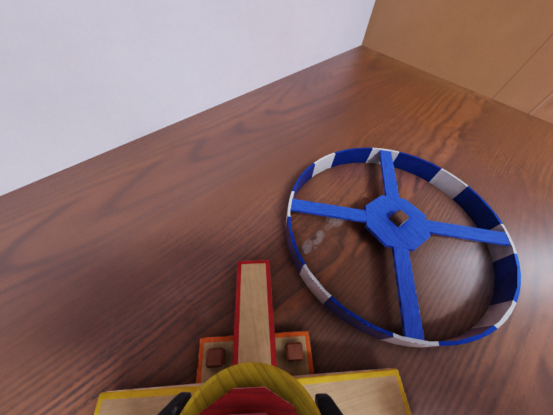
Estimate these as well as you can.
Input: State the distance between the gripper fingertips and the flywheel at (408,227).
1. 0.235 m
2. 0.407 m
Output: 1
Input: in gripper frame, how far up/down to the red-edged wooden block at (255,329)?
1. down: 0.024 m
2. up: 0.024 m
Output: 1
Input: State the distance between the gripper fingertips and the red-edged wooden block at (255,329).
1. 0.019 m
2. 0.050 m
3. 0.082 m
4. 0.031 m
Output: 3
